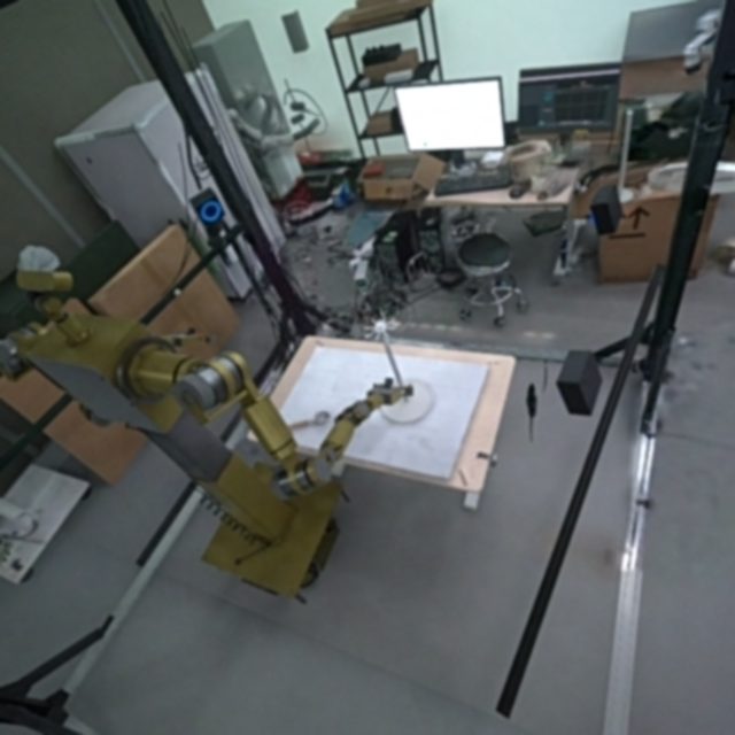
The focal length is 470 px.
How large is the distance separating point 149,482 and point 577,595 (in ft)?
7.603

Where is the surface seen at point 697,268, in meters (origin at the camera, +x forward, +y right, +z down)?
(2.584, 1.798, -0.541)

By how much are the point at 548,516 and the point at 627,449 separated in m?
0.486

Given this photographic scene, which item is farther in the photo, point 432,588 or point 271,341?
point 271,341

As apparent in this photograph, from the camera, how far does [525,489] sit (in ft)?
7.062

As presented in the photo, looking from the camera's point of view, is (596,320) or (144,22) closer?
(144,22)

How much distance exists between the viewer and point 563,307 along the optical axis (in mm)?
2788

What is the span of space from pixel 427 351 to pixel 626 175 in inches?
63.12

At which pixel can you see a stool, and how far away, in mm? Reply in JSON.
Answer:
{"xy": [489, 253], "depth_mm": 2606}

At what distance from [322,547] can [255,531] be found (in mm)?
302

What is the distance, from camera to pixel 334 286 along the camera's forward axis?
11.612ft

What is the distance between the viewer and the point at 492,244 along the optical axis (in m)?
2.642

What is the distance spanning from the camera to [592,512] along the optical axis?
2.010 metres

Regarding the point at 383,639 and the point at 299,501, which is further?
the point at 299,501

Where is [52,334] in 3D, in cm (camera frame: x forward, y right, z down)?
(128.4, -85.3, -8.9)

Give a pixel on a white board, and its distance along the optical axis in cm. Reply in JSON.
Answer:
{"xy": [412, 447], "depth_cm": 172.6}

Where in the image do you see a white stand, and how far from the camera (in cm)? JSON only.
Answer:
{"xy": [423, 404], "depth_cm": 182.3}

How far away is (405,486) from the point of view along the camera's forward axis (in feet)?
7.639

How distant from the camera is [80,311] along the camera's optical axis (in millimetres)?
2588

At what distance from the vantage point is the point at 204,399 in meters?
1.044
